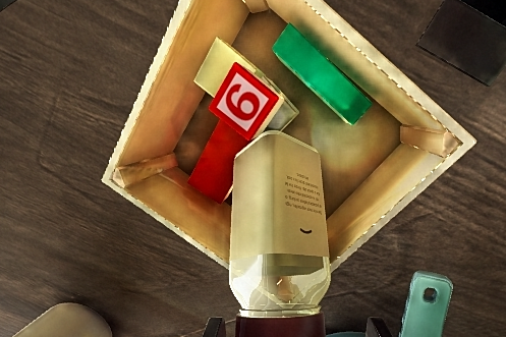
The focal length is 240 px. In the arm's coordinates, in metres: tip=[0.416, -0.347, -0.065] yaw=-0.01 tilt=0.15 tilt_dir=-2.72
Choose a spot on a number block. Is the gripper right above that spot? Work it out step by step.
Number block: at (238, 101)
Where the gripper would land: (294, 313)
Error right in the image ≈ -0.030 m
Error up in the image ≈ 0.109 m
Image right, in the arm's axes = (cos(yaw), sin(yaw)) = (cos(-0.01), sin(-0.01)) = (1.000, -0.010)
Image up, in the arm's axes = (-sin(yaw), cos(yaw)) = (0.010, 1.000)
Move = error right · image right + error up · image up = -0.030 · (1.000, -0.010) + 0.109 · (0.010, 1.000) = (-0.029, 0.109) m
Goal = tip + move = (0.416, -0.347) + (-0.029, 0.109) = (0.387, -0.238) m
Length of the move = √((-0.029)² + 0.109²) = 0.113 m
Lined up (within 0.02 m)? 0.113 ≥ 0.02, so no
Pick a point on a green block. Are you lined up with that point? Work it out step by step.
Green block: at (318, 69)
Where the gripper would land: (294, 313)
Error right in the image ≈ 0.006 m
Error up in the image ≈ 0.124 m
Image right, in the arm's axes = (cos(yaw), sin(yaw)) = (cos(-0.01), sin(-0.01)) = (1.000, -0.010)
Image up, in the arm's axes = (-sin(yaw), cos(yaw)) = (0.010, 1.000)
Move = error right · image right + error up · image up = 0.006 · (1.000, -0.010) + 0.124 · (0.010, 1.000) = (0.007, 0.124) m
Goal = tip + move = (0.416, -0.347) + (0.007, 0.124) = (0.423, -0.223) m
Length of the move = √(0.007² + 0.124²) = 0.124 m
Lined up (within 0.02 m)? 0.124 ≥ 0.02, so no
